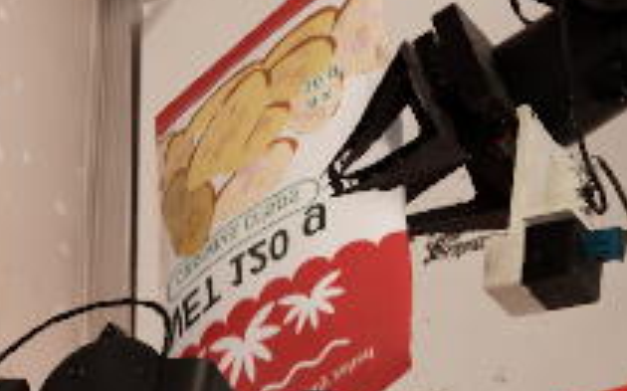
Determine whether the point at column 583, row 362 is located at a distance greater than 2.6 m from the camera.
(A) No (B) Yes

(A) No

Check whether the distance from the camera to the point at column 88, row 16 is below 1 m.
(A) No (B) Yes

(A) No

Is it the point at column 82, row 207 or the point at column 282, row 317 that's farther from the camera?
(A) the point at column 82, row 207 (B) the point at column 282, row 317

(A) the point at column 82, row 207

